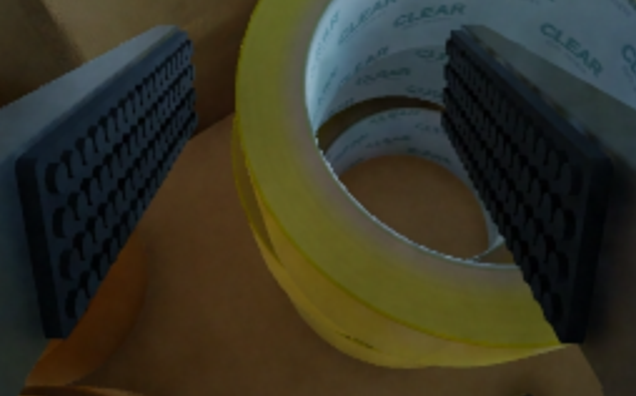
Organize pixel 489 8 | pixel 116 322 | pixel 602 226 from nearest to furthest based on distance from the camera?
pixel 602 226 < pixel 489 8 < pixel 116 322

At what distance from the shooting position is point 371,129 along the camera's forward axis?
294 millimetres

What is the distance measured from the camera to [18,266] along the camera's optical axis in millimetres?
62

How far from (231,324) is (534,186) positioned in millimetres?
257

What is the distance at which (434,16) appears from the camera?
197mm

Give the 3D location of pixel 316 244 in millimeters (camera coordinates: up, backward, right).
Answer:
(-10, -139, 0)

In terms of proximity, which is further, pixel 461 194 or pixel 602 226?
pixel 461 194

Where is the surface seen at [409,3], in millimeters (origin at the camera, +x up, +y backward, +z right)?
(56, -188, 26)

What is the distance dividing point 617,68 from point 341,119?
126mm

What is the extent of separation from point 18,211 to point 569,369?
29.3cm

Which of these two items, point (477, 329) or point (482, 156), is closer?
point (482, 156)

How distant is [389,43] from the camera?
0.675ft

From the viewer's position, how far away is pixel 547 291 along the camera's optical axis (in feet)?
0.229

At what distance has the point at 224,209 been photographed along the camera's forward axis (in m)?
0.331

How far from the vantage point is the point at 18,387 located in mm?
62

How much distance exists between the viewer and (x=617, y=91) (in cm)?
17.7

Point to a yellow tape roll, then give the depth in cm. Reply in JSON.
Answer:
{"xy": [604, 6], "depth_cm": 16.5}

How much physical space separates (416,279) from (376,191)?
198 millimetres
